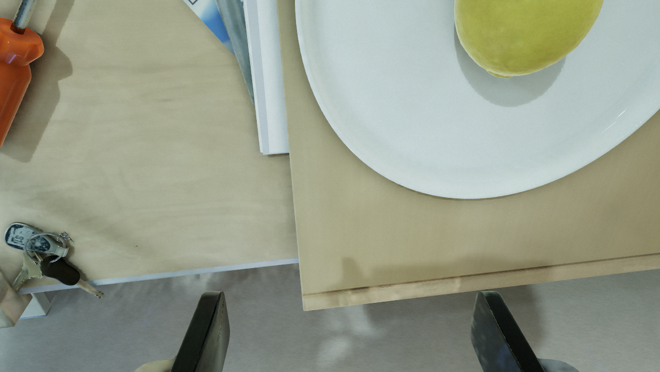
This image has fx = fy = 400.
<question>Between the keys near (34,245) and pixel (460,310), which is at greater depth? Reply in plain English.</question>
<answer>Checking the keys near (34,245) against pixel (460,310), the farther from the camera turns out to be pixel (460,310).</answer>
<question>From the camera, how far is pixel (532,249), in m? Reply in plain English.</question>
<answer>From where the picture was taken, pixel (532,249) is about 0.360 m away.</answer>
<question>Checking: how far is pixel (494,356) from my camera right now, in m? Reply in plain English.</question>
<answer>In camera coordinates, pixel (494,356) has a depth of 0.123 m.</answer>
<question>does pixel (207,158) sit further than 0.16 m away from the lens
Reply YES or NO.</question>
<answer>YES.</answer>
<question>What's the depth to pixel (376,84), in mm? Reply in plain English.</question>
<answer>The distance between the lens and pixel (376,84) is 254 mm.</answer>
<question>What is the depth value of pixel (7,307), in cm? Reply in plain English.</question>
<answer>Measured from the camera, pixel (7,307) is 34.3 cm away.</answer>
